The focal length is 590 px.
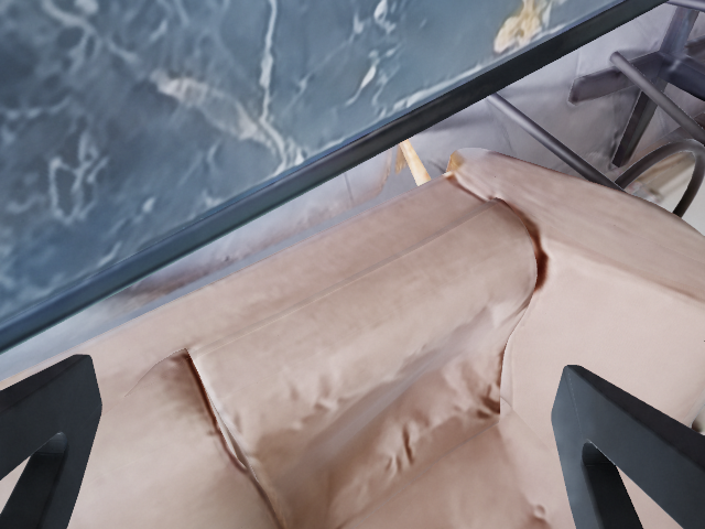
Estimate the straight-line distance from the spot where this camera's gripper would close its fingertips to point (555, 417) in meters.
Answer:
0.045

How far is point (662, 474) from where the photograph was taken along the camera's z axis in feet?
0.265

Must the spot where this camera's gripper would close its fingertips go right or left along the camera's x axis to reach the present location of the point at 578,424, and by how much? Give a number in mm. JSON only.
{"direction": "right", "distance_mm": 45}

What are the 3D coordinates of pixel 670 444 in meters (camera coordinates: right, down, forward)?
(0.043, 0.024, 0.079)

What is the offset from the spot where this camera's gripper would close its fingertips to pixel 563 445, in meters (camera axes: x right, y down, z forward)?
(0.045, 0.011, -0.003)

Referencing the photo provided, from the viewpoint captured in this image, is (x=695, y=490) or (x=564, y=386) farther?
(x=564, y=386)

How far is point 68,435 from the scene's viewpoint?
10.2 cm

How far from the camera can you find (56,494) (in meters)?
0.099

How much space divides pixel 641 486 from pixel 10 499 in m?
0.099

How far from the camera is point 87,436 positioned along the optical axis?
0.110 meters

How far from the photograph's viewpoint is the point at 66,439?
102mm

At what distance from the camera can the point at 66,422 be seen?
0.101 m

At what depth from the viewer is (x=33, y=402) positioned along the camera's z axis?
90 millimetres

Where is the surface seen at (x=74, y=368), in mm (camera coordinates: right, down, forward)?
(-49, 18, 103)

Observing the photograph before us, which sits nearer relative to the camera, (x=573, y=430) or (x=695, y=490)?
(x=695, y=490)

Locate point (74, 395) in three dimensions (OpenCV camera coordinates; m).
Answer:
(-0.049, 0.023, 0.104)

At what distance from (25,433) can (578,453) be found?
9.2 centimetres

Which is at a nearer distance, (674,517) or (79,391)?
(674,517)

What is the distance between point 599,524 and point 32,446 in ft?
0.301

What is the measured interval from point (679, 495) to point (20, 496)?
0.326 feet

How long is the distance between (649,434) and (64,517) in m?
0.096

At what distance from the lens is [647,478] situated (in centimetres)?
8.4

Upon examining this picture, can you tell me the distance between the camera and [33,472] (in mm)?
99
